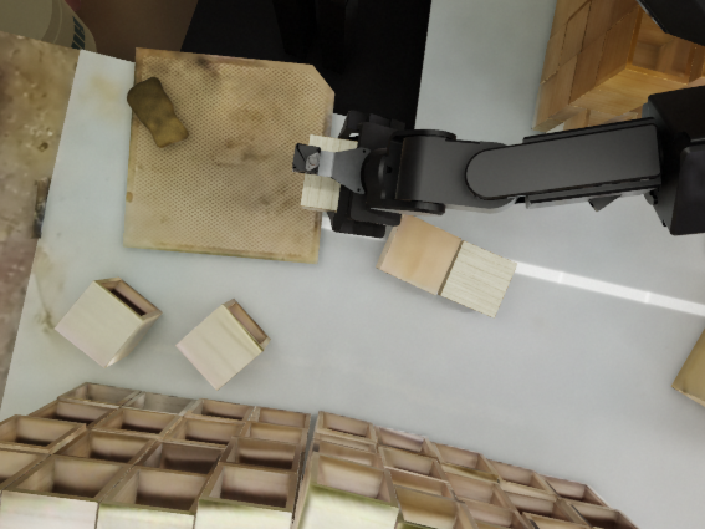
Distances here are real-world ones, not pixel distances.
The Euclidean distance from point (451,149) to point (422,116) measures 634 mm.
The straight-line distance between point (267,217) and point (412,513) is 459 mm.
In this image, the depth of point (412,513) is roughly 572 mm.
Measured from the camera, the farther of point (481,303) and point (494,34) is point (494,34).
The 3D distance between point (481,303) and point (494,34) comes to 612 mm.
